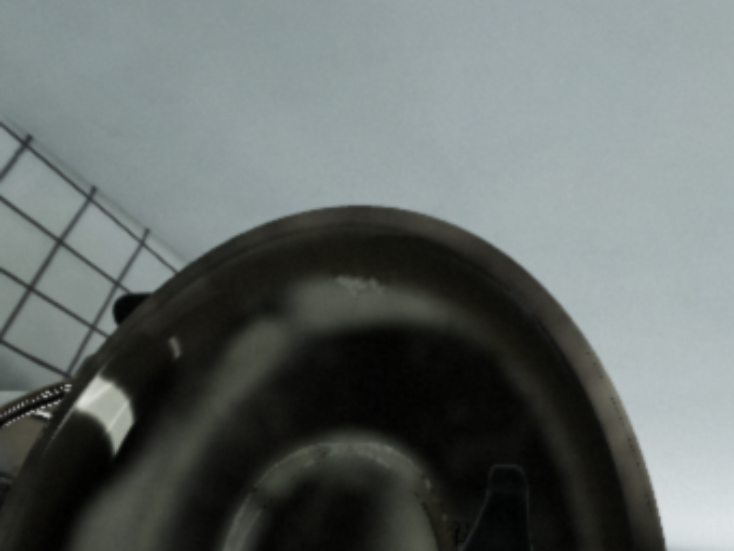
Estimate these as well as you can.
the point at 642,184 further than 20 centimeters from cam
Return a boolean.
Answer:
true
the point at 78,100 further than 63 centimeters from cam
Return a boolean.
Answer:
false
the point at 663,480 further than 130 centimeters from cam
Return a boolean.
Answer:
false
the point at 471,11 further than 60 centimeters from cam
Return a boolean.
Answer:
false
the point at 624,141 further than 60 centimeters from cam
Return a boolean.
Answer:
false
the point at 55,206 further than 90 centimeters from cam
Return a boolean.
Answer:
false
